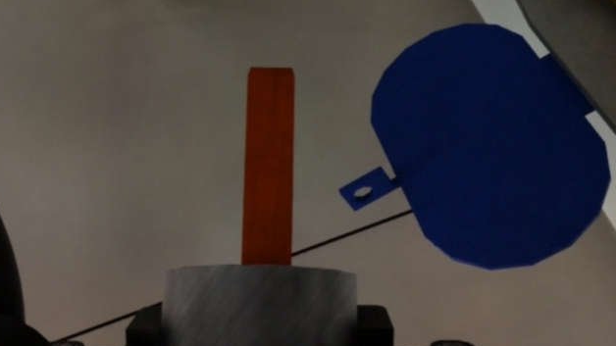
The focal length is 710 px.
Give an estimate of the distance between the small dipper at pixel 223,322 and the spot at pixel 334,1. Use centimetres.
76.6 centimeters
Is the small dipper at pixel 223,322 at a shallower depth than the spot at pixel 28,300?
yes
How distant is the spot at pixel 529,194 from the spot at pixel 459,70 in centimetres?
8.3 centimeters
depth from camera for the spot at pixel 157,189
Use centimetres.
78.3 centimeters
